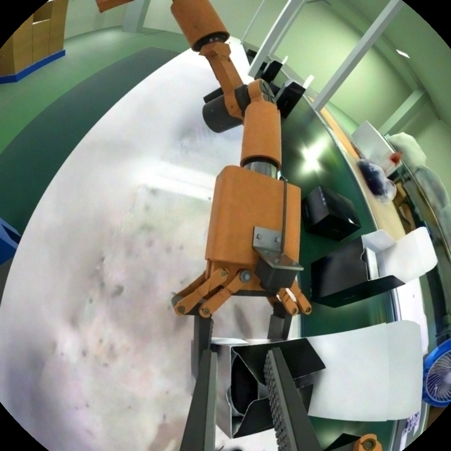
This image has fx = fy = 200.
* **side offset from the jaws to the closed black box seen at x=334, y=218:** 193 mm right.
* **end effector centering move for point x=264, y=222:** 23 mm right, 67 mm up.
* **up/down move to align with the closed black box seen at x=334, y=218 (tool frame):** 46 mm up.
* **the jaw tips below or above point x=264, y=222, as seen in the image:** Below.
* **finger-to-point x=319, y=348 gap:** 68 mm.
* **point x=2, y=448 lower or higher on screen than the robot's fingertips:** Lower.
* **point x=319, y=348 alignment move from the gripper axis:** 63 mm right, 18 mm down.
